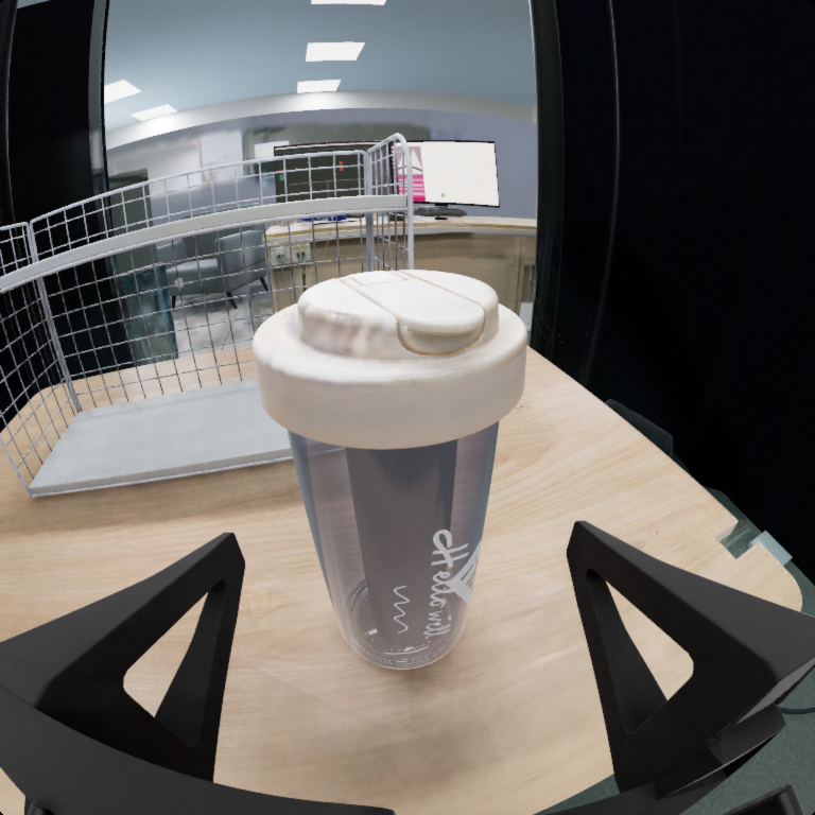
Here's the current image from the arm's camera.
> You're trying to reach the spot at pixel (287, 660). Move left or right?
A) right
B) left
B
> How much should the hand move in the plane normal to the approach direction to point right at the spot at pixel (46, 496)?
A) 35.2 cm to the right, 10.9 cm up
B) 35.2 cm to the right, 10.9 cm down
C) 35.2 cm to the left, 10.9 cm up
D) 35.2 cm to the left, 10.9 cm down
D
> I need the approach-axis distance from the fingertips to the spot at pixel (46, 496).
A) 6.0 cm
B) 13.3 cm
B
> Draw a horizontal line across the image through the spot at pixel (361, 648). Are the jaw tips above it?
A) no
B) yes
B
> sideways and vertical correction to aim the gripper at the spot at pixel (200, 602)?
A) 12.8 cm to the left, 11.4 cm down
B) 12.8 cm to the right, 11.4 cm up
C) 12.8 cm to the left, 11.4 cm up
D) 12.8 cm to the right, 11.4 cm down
A
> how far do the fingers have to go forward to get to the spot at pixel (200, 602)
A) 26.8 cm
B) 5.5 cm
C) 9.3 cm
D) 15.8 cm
B
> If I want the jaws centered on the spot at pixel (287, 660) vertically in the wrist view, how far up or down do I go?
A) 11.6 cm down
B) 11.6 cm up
A
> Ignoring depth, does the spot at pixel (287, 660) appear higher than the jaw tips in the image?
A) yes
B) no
B
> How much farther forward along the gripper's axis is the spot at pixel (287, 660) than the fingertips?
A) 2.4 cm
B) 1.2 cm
A
